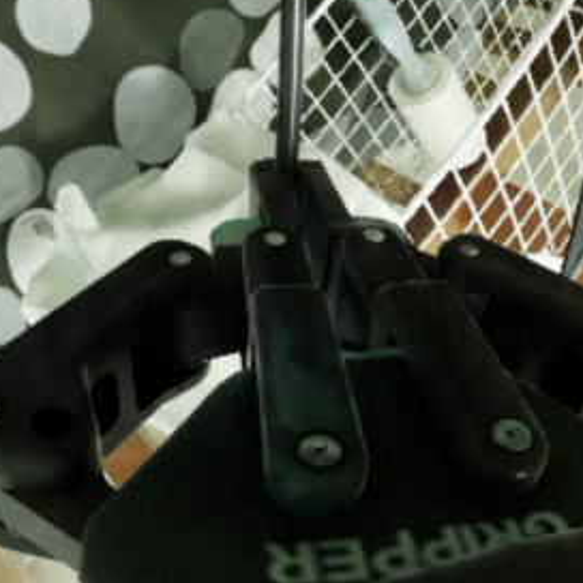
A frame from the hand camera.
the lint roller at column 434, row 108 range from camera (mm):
552
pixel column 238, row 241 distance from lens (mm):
135
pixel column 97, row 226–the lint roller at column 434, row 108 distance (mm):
303
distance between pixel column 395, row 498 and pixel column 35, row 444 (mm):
45
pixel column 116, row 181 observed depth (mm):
630
